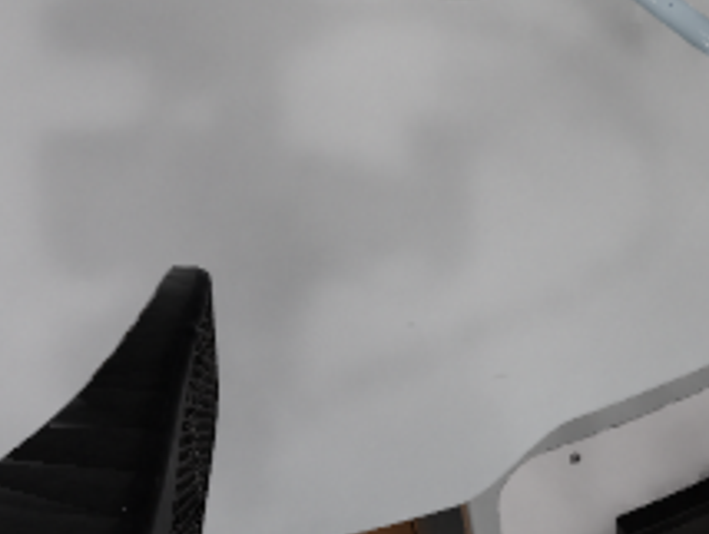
- For this image, determine the depth of point (402, 97). I need it in millimeters.
= 284
- Point (412, 111) and point (356, 515): how much farther off is the second one, in millimeters?
= 53
- Please tell me the depth of point (657, 346) as seen from the camera. I need it in millimeters.
= 335
